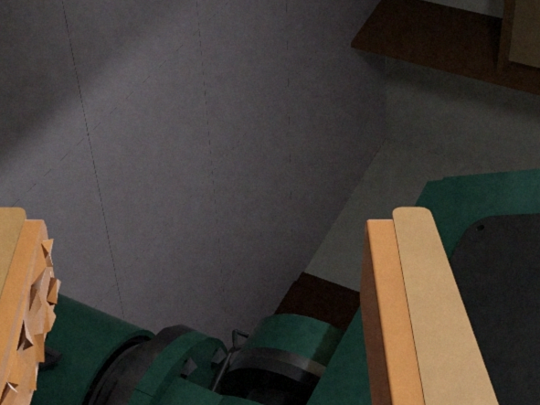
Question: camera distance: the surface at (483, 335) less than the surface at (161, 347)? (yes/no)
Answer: yes

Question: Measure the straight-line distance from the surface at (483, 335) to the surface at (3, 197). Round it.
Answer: approx. 142 centimeters

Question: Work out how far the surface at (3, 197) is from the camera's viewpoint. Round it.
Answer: approx. 174 centimeters

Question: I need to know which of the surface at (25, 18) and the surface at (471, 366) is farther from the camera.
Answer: the surface at (25, 18)

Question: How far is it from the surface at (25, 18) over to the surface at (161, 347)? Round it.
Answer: approx. 120 centimeters

